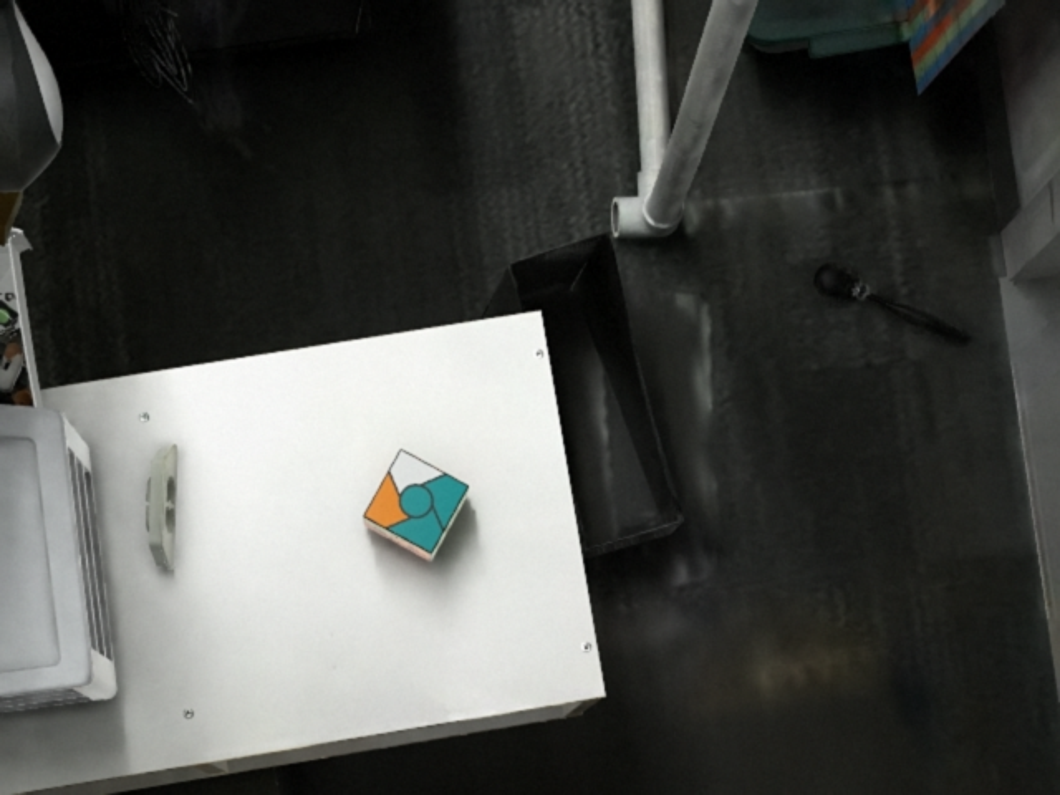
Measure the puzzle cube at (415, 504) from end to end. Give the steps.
Physical span ≈ 6.5 cm
Endpoints: (395, 541), (436, 467)
Apparent span = √((436 - 395)² + (541 - 467)²) = 85 px
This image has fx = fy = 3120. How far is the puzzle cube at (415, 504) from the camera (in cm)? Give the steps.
Distance = focal length · physical span / apparent span = 3120 · 6.5 / 85 = 238.6 cm
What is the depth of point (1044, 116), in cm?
295.6
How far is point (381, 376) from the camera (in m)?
2.353
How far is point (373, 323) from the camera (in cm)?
315.6
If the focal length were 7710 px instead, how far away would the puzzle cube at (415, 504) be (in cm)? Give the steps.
Distance = focal length · physical span / apparent span = 7710 · 6.5 / 85 = 589.6 cm
